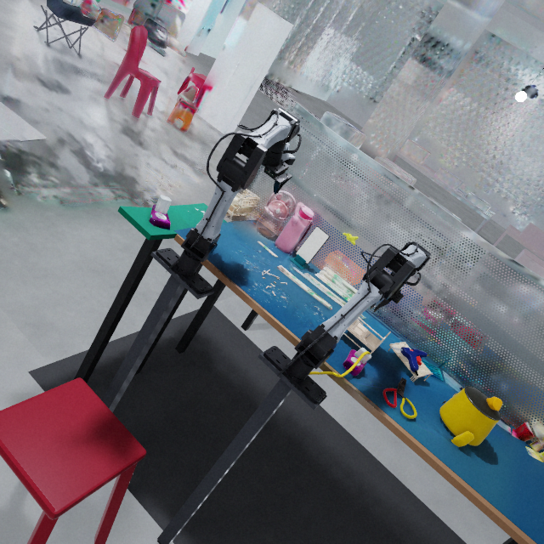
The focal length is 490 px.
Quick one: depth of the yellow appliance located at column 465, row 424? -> 1.58 m
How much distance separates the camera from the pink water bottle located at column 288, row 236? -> 2.06 m
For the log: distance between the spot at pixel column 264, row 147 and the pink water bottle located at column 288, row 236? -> 0.80 m
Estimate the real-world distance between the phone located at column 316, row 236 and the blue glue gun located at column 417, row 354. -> 0.61 m
